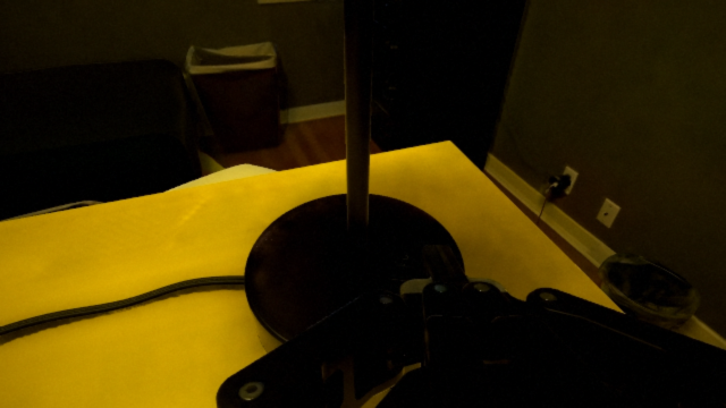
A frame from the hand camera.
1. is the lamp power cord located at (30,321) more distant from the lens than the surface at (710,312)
Nope.
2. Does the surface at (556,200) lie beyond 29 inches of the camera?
Yep.
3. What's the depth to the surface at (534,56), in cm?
Approx. 179.5 centimetres.
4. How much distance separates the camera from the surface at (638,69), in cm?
Approx. 137.3 centimetres.
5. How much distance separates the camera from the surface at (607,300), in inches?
Approx. 8.8 inches.
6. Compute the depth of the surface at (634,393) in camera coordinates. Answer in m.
Approx. 0.104 metres.
